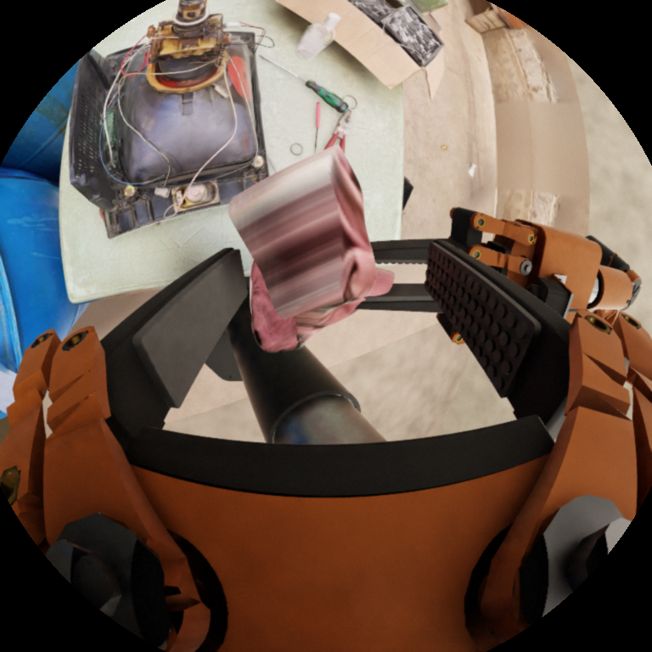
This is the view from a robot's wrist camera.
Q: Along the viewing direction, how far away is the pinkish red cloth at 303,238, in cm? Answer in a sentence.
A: From the lens, the pinkish red cloth at 303,238 is about 6.9 cm away.
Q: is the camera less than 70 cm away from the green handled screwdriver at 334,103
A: Yes
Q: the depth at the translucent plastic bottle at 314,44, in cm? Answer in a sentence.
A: Measured from the camera, the translucent plastic bottle at 314,44 is 28.5 cm away.
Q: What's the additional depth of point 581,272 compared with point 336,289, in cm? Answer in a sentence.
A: Subtracting the depth of point 336,289 from that of point 581,272 gives 4.3 cm.
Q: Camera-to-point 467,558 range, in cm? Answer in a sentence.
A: By my estimate, point 467,558 is 1.0 cm from the camera.
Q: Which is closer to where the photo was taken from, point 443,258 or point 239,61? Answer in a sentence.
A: Looking at point 443,258 and point 239,61, what sits nearer the lens is point 443,258.
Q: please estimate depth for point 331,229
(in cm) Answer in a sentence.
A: The camera's distance to point 331,229 comes out to 6.7 cm.
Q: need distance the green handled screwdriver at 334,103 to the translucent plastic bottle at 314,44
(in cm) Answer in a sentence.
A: The direct distance between the green handled screwdriver at 334,103 and the translucent plastic bottle at 314,44 works out to 16.3 cm.
